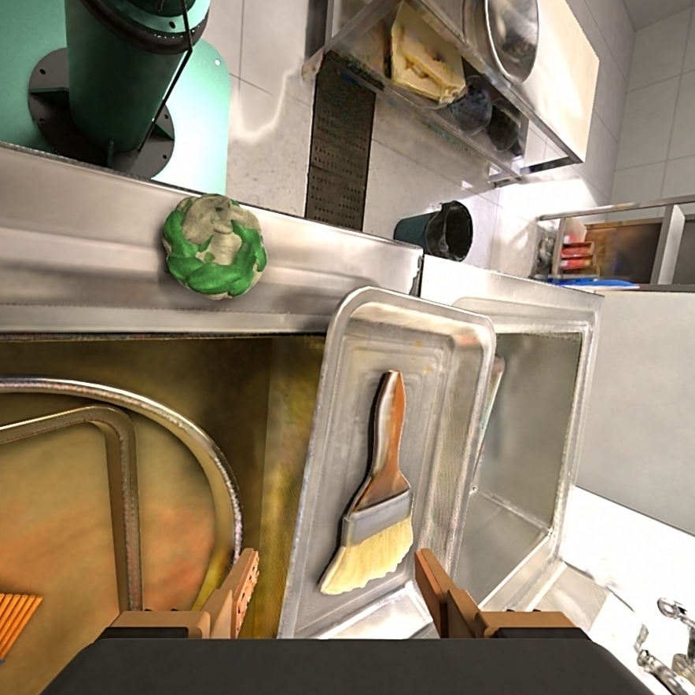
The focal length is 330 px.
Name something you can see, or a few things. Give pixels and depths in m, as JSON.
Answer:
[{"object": "round metal basin", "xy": [203, 449], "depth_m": 0.282}, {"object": "bristle brush", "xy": [384, 486], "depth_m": 0.282}]

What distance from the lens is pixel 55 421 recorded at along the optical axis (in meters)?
0.207

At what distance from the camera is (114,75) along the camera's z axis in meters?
0.385

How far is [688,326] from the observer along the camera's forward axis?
933 millimetres

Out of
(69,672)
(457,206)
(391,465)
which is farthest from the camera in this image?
(457,206)

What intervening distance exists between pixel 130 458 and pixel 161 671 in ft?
0.722

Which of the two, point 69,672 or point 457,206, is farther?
point 457,206

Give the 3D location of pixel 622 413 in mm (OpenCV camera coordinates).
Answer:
(822, 193, 1051)

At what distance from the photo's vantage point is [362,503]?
270 millimetres

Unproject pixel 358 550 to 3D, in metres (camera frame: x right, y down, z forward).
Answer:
(0.008, 0.162, 0.274)

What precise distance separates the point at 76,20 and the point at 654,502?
158.4 centimetres

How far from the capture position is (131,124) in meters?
0.515

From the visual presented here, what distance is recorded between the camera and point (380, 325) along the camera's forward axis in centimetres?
26.4

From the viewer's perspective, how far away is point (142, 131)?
569 millimetres

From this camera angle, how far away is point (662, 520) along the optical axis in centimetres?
100.5

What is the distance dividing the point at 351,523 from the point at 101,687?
0.211 metres

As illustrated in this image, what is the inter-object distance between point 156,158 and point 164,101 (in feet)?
0.904

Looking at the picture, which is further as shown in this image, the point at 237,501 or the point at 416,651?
the point at 237,501
